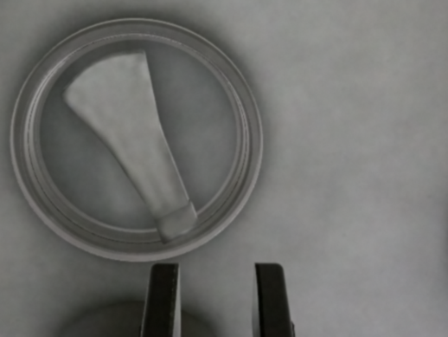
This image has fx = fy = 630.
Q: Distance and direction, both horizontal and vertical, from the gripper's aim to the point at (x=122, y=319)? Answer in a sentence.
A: For a straight-on approach to the point at (x=122, y=319), shift the end effector 3.6 cm left and 6.7 cm down.
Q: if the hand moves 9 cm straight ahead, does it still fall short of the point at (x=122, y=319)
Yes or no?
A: No.
